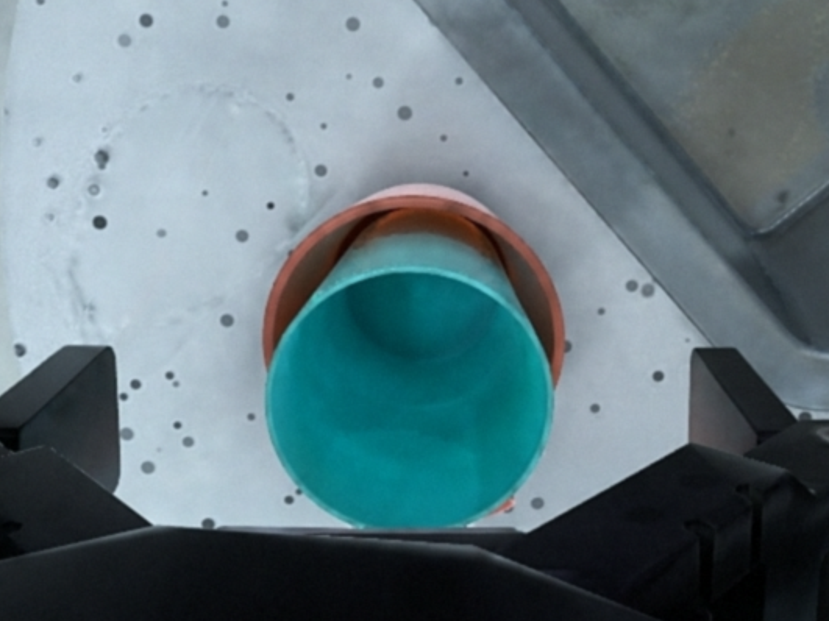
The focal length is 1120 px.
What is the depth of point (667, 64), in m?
0.312
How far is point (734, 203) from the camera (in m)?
0.321
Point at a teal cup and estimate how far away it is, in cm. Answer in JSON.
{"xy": [367, 376], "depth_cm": 23.8}
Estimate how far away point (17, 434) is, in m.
0.130
